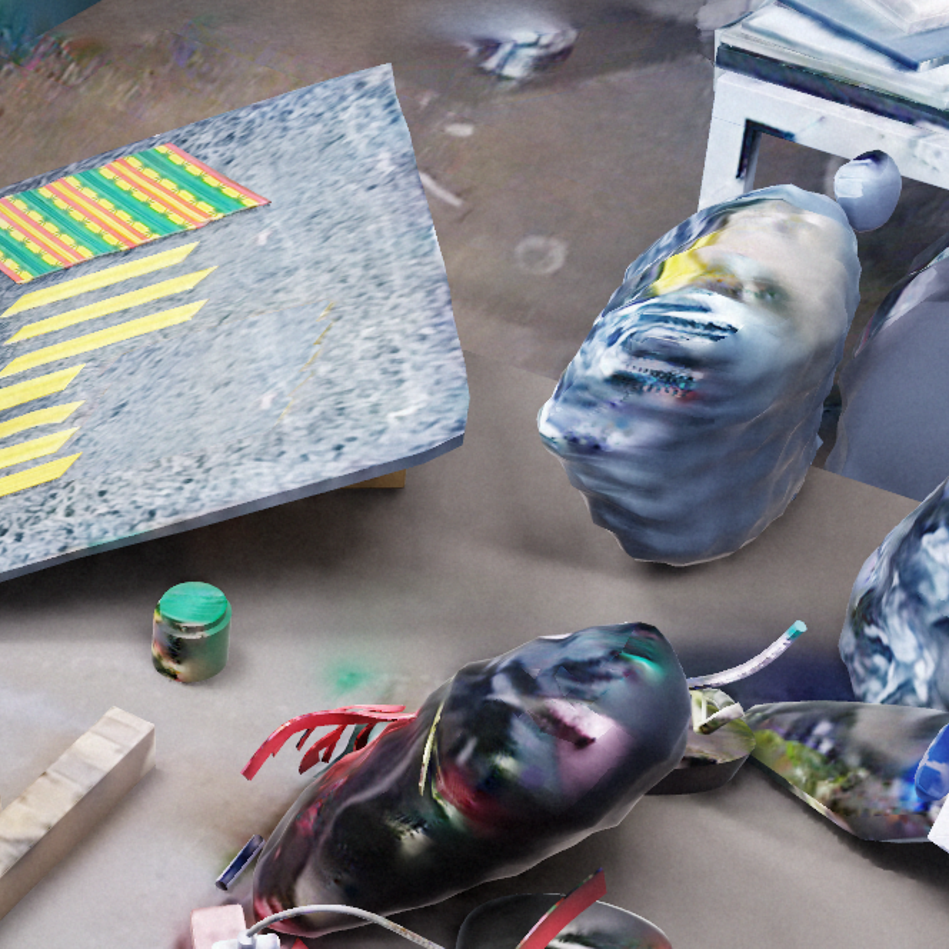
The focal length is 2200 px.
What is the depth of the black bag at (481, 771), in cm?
146.3
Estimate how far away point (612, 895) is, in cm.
146.8
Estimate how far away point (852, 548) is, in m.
1.777
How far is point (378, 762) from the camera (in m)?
1.420
